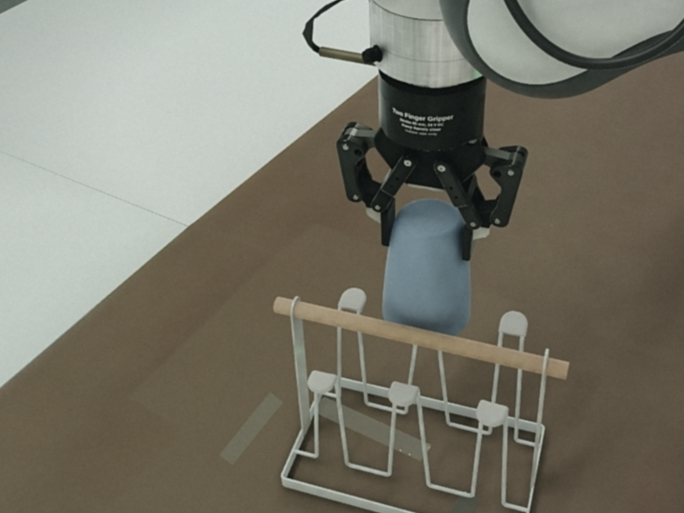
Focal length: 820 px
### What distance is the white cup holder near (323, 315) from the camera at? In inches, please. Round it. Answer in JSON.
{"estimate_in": 27}

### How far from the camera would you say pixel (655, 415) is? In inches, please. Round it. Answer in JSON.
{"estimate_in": 32}

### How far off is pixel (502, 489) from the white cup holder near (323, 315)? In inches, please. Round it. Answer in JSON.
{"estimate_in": 9}

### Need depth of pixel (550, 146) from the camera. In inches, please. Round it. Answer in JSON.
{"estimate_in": 47}

